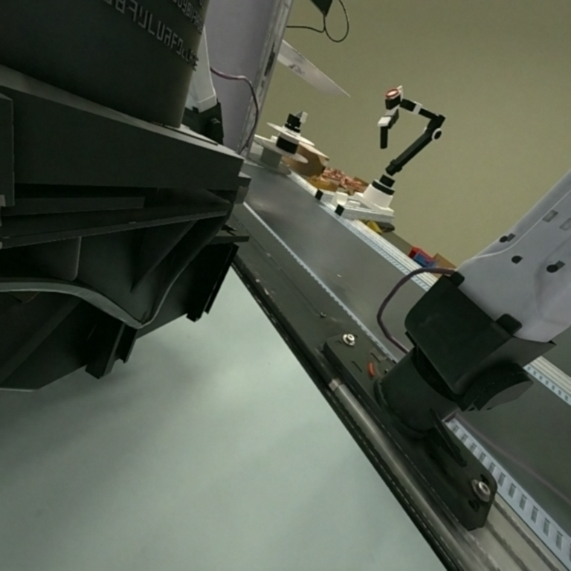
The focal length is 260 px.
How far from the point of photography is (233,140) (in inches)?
35.96

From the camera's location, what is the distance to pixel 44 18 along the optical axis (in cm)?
3.7

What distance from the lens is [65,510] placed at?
0.147 metres

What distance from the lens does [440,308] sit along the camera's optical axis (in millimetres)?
205

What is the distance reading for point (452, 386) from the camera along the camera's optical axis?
0.196 meters

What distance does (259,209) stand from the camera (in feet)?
2.059

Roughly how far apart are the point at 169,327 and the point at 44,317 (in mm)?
191

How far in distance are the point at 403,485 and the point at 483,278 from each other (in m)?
0.210

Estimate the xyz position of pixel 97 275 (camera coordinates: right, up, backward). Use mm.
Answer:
(-64, 3, -88)

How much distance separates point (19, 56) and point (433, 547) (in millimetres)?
352

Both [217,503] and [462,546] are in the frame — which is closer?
[217,503]

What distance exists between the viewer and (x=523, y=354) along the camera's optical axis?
0.604 ft

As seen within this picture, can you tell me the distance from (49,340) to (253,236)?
1.345ft

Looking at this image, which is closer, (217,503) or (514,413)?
(217,503)

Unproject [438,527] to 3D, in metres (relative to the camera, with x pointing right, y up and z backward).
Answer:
(0.129, -0.204, -0.220)

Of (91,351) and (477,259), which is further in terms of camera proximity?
(477,259)

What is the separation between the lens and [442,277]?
20.8 centimetres
